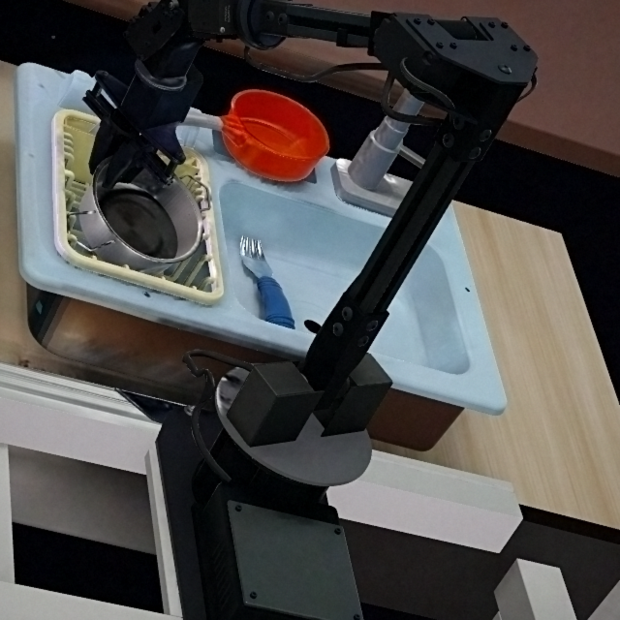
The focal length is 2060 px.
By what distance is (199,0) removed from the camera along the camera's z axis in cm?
140.8

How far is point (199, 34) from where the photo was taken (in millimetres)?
1413

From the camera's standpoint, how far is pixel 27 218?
1.50m

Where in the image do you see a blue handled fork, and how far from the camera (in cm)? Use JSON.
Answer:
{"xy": [284, 316], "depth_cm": 161.9}

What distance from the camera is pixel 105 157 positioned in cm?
155.1

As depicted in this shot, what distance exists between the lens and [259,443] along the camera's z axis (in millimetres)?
1371

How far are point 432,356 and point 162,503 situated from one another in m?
0.34

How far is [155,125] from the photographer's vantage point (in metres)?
1.53

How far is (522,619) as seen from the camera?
1.59m

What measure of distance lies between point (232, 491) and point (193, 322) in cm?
16.4

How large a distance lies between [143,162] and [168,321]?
127mm

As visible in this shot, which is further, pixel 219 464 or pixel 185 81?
pixel 185 81

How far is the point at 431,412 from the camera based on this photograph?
5.276 feet

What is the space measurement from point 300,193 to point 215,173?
3.11 inches

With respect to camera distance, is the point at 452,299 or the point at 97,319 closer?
the point at 97,319

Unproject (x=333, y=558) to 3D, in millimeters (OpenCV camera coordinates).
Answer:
(16, 165, 1373)

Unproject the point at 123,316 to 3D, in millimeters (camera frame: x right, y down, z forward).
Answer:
(-136, 5, 1503)

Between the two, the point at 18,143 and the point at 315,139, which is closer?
the point at 18,143
